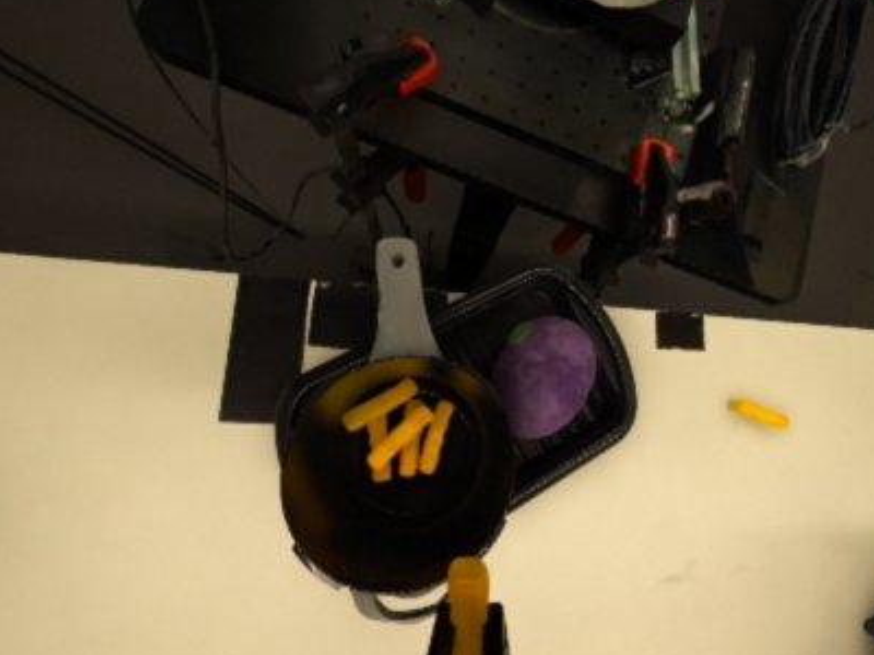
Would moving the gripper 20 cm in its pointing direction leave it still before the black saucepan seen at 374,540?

No

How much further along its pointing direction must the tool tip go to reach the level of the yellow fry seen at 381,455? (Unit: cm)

10.5 cm

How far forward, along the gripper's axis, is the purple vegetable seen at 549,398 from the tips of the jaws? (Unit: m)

0.087 m

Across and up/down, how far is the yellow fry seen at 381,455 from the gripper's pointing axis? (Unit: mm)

Left: 64 mm, up: 37 mm

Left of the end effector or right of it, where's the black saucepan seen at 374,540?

Left

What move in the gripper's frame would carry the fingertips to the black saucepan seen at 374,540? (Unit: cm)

Left: 6.2 cm, down: 1.0 cm, forward: 8.9 cm

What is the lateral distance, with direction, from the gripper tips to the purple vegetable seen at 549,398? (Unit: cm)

Right: 4.5 cm

